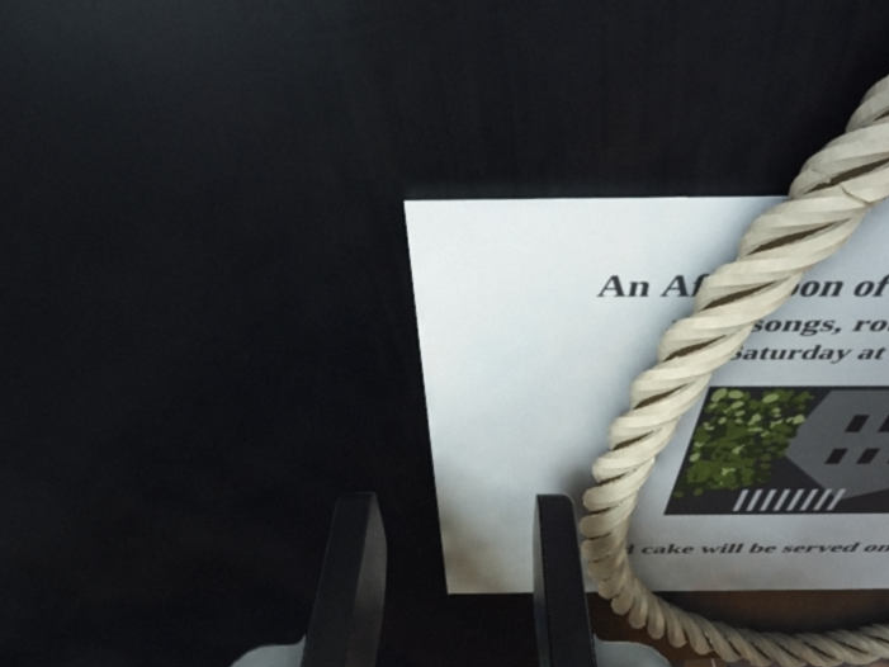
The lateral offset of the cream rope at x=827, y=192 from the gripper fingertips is 0.051 meters to the right.
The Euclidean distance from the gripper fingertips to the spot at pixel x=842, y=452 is 0.087 meters.
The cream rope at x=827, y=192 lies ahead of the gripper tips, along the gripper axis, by 0.007 meters.
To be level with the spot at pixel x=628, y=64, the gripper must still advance 0.019 meters.
